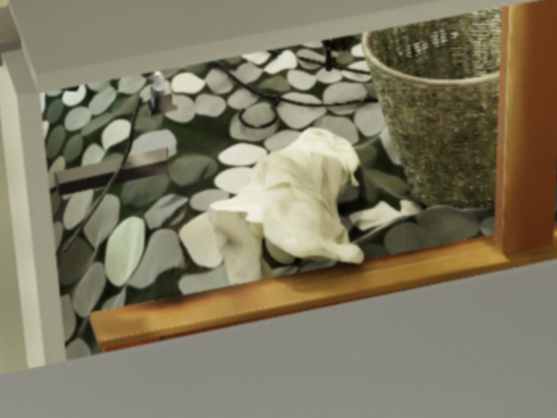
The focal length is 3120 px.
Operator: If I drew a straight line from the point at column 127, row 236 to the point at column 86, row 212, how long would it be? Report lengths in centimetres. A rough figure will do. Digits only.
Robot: 12
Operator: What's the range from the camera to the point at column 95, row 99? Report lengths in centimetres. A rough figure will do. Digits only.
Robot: 492
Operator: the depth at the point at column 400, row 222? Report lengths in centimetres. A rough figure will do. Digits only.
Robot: 449
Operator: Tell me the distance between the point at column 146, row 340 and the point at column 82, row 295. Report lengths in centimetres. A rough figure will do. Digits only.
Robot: 45
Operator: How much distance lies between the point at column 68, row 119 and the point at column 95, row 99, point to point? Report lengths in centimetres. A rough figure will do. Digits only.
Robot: 5
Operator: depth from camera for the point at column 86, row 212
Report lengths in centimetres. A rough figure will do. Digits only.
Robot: 477
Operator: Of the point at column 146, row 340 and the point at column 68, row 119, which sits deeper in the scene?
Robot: point at column 68, row 119
